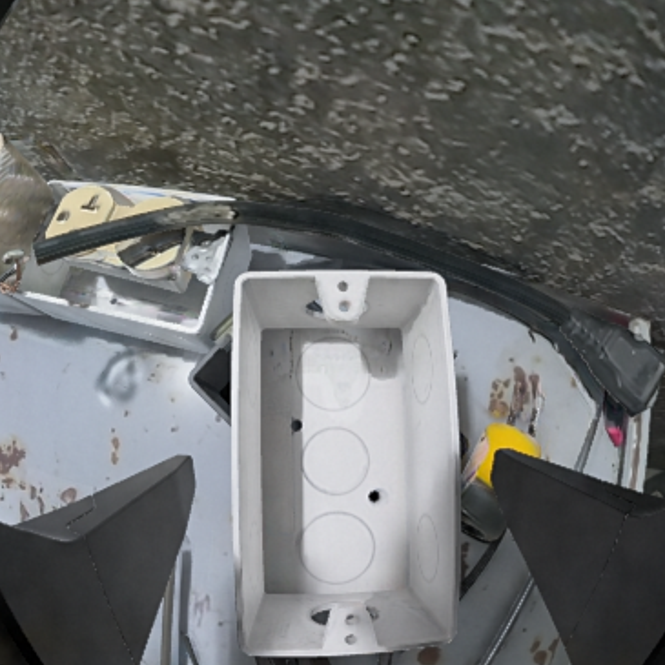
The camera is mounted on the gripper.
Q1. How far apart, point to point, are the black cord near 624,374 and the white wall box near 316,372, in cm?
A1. 14.0cm

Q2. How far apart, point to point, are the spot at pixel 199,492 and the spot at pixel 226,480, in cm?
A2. 1.5cm

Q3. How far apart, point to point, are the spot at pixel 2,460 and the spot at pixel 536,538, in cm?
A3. 25.0cm

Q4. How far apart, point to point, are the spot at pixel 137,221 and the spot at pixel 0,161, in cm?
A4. 6.9cm

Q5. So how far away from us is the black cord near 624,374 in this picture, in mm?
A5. 160mm

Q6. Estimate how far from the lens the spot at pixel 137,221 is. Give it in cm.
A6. 13.8cm

